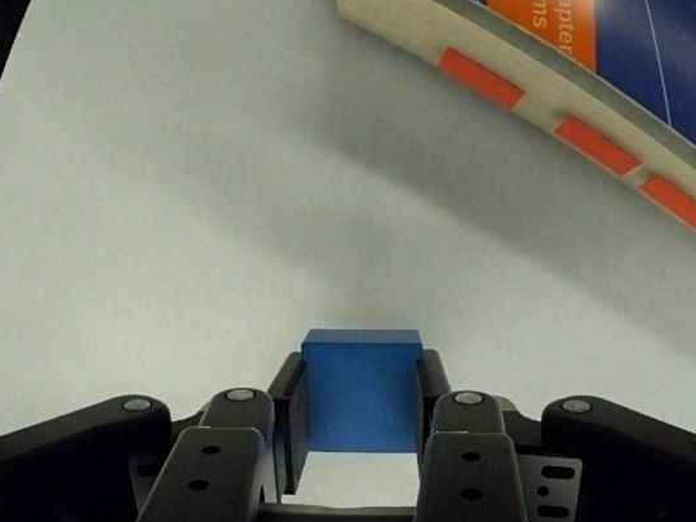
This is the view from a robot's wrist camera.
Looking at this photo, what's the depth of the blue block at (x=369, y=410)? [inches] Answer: Close to 5.0 in.
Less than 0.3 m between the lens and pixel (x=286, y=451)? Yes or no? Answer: yes
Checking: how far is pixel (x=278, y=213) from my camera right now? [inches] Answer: The depth is 6.7 in.
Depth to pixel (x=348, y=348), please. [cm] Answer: Depth: 12.6 cm.
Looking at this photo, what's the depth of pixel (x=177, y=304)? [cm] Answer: About 17.5 cm.
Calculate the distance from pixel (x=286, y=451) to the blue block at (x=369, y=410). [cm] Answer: They're about 3.1 cm apart.
